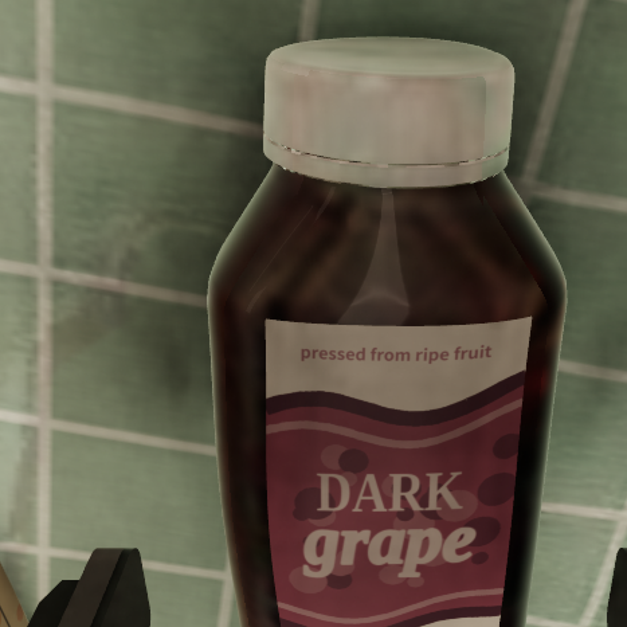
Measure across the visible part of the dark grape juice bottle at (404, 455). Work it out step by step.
True size ≈ 6.0 cm
Edge pixels: (216, 455), (547, 455)
Apparent size = 547 - 216 = 331 px
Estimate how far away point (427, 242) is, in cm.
12.3
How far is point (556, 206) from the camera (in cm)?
16.1
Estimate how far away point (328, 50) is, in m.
0.131
